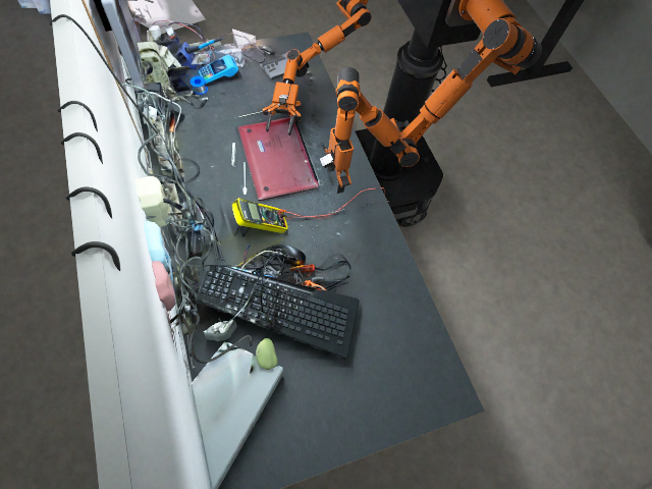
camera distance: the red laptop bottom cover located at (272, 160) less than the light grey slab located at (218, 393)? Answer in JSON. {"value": false}
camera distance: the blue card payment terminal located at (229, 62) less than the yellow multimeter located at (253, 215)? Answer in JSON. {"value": false}
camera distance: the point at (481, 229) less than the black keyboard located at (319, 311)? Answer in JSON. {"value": false}
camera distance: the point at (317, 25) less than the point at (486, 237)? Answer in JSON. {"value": false}
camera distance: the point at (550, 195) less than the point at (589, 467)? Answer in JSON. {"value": false}
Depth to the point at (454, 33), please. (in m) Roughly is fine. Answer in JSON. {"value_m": 1.4}
